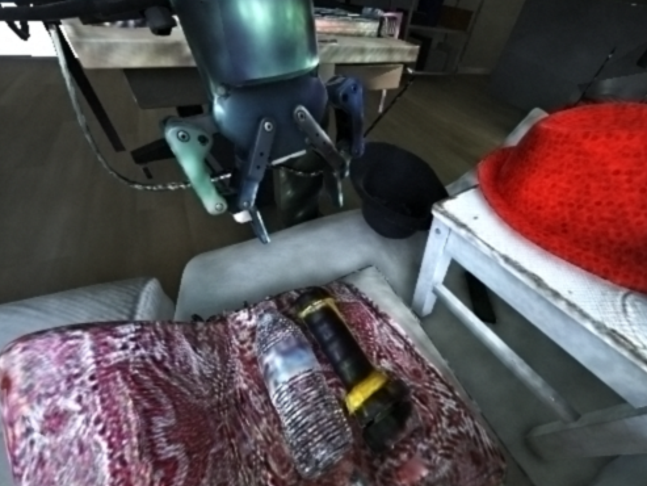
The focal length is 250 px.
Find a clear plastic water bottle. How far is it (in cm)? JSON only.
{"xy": [302, 388], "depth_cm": 25.9}
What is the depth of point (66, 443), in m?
0.181
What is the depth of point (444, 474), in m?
0.260
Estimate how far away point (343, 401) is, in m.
0.305
